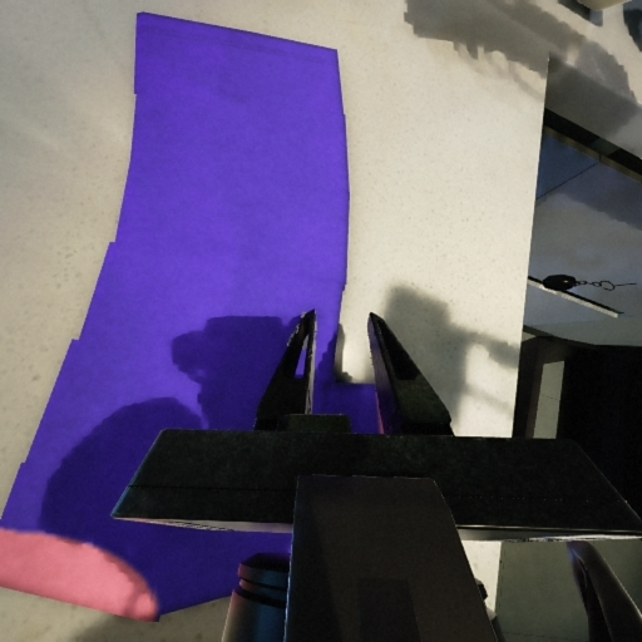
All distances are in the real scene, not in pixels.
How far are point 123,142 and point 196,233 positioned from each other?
9.4 cm

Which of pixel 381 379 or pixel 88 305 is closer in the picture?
pixel 381 379

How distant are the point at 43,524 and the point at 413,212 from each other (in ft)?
1.066

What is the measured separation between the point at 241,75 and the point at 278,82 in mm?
30

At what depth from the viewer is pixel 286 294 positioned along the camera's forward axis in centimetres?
14.3

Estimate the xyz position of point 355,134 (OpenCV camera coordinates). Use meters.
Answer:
(0.032, -0.174, 0.182)

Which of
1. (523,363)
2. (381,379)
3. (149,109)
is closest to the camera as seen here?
(381,379)

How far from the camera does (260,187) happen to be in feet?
0.490

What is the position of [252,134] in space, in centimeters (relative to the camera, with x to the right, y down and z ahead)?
(-5.4, -14.7, 15.4)

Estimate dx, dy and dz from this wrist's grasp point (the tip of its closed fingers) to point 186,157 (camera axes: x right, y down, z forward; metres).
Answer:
(-0.111, -0.116, 0.021)

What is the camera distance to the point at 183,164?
142mm

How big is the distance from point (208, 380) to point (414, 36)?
0.396 m

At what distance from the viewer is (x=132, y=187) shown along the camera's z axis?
134mm

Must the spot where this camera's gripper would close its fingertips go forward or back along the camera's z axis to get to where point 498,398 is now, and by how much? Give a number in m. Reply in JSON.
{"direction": "forward", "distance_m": 0.051}

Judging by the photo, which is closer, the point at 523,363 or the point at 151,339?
the point at 151,339

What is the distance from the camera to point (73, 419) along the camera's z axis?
0.113m

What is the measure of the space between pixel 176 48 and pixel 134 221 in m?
0.148

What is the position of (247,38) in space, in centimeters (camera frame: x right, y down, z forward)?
(-6.2, -23.8, 16.4)

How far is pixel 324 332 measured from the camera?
144mm

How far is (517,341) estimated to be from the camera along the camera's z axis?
7.22 inches

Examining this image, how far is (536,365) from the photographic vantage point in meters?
0.246

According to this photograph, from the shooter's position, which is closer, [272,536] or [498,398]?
[272,536]

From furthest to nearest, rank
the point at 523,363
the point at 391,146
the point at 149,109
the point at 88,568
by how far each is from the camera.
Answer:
the point at 523,363
the point at 391,146
the point at 149,109
the point at 88,568

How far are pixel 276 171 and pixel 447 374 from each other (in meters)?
0.217

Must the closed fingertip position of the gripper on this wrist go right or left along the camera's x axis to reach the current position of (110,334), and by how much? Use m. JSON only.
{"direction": "left", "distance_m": 0.143}

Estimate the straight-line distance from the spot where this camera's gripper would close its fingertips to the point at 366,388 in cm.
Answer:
6.2

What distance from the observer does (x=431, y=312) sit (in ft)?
0.564
